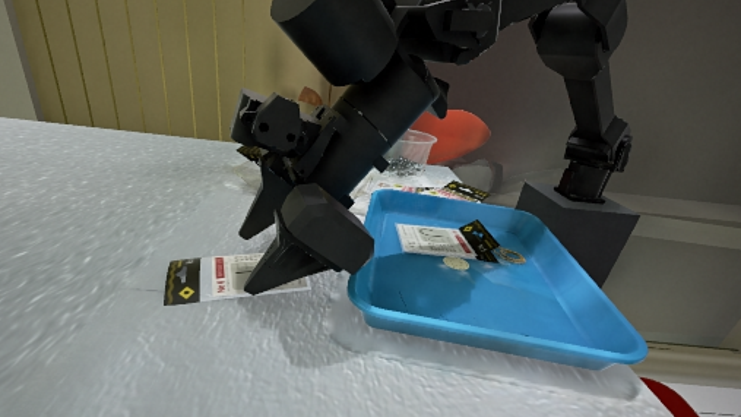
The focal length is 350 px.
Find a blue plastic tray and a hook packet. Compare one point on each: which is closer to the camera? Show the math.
Blue plastic tray: at (560, 331), depth ≈ 29.1 cm
Hook packet: at (447, 243), depth ≈ 40.4 cm
Compare the depths: 29.1 < 40.4
Answer: blue plastic tray
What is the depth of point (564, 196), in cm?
65.4
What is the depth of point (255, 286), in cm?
26.8
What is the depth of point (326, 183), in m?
0.267
